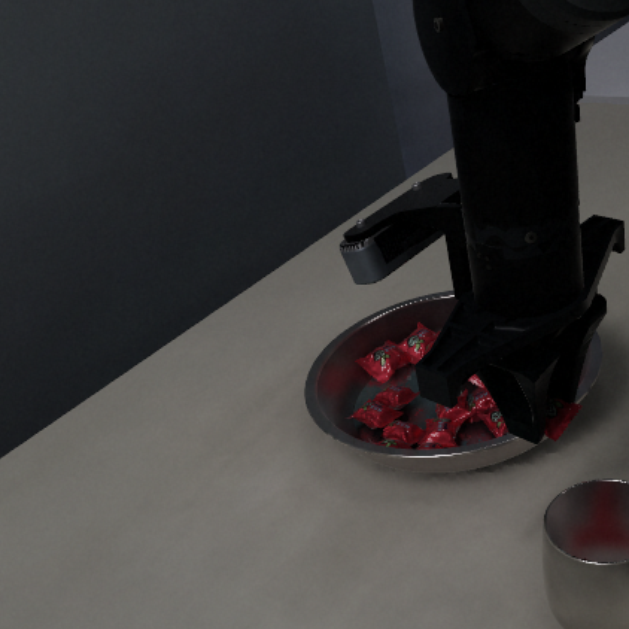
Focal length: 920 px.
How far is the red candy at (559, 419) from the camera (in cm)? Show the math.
Actual size ≈ 2.4 cm
Opposite edges: (554, 439), (564, 400)
Size in the image = √((564 − 554)² + (439 − 400)²) = 40 px
Distance = focal length × actual size / size in the image = 920 × 2.4 / 40 = 55.2 cm
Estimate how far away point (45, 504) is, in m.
0.712
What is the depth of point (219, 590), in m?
0.598
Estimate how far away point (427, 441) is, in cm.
67.2
